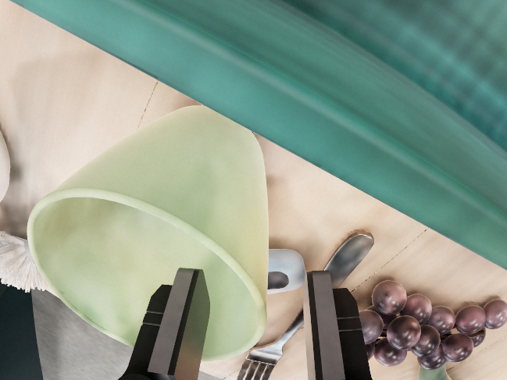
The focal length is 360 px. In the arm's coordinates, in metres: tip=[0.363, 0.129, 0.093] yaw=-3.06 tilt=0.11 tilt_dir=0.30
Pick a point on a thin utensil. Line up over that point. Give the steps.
Thin utensil: at (256, 356)
Going straight down, the gripper lands at: (261, 265)
Gap right in the picture ≈ -0.019 m
Gap up in the picture ≈ -0.177 m
Picture right, in the arm's axes = (cos(yaw), sin(yaw)) = (cos(-3.06), sin(-3.06)) = (-0.997, -0.082)
Picture up, in the arm's axes = (-sin(yaw), cos(yaw)) = (0.082, -0.997)
Move = gap right × picture right + gap up × picture up = -0.019 × (-0.997, -0.082) + (-0.177) × (0.082, -0.997) = (0.004, 0.178) m
Target = tip + move = (0.363, 0.129) + (0.004, 0.178) = (0.367, 0.307) m
Length of the move = √(0.004² + 0.178²) = 0.178 m
Lined up to begin with (within 0.02 m)? 0.178 ≥ 0.02, so no
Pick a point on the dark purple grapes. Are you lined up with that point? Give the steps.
Dark purple grapes: at (425, 334)
Going straight down, the gripper lands at: (261, 265)
Gap right in the picture ≈ 0.088 m
Gap up in the picture ≈ -0.093 m
Picture right, in the arm's axes = (cos(yaw), sin(yaw)) = (cos(-3.06), sin(-3.06)) = (-0.997, -0.082)
Picture up, in the arm's axes = (-sin(yaw), cos(yaw)) = (0.082, -0.997)
Move = gap right × picture right + gap up × picture up = 0.088 × (-0.997, -0.082) + (-0.093) × (0.082, -0.997) = (-0.095, 0.086) m
Target = tip + move = (0.363, 0.129) + (-0.095, 0.086) = (0.268, 0.215) m
Length of the move = √((-0.095)² + 0.086²) = 0.128 m
Lined up (within 0.02 m)? 0.128 ≥ 0.02, so no
